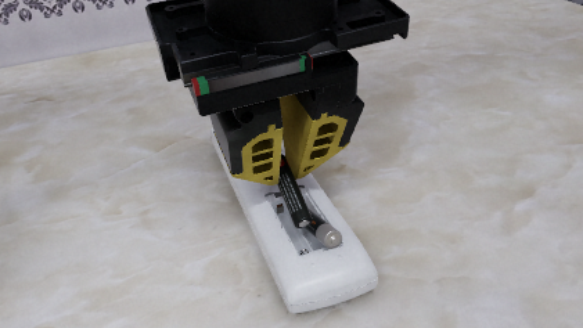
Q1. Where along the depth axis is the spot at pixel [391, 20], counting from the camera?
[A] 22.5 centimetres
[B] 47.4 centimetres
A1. [A] 22.5 centimetres

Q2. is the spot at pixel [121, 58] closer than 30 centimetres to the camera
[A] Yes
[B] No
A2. [B] No

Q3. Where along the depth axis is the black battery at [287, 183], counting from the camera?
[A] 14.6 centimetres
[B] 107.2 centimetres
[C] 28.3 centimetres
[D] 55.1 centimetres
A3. [C] 28.3 centimetres

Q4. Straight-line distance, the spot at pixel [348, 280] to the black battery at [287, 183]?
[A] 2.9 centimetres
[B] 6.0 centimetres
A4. [B] 6.0 centimetres

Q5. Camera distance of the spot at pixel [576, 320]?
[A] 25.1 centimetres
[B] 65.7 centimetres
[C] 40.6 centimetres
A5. [A] 25.1 centimetres

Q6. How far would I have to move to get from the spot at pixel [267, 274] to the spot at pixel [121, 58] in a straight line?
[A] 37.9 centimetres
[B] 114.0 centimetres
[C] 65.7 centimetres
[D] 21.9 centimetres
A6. [A] 37.9 centimetres

